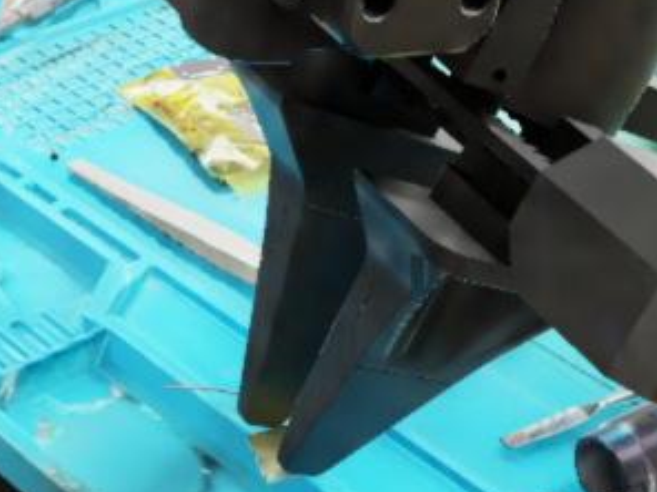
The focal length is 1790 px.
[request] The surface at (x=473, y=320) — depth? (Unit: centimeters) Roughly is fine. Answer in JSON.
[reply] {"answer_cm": 35}
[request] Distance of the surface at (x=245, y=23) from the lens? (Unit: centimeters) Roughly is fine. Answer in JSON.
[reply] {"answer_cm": 29}
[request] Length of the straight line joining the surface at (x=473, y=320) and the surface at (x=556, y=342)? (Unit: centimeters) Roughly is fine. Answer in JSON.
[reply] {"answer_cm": 14}
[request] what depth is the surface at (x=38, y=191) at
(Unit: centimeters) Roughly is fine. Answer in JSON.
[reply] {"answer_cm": 55}
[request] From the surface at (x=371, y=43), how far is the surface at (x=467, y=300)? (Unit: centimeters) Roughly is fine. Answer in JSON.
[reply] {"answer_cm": 9}
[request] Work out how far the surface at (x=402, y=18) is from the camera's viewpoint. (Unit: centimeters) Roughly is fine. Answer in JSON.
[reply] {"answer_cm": 28}
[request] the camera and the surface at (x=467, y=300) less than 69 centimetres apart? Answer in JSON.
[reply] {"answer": true}
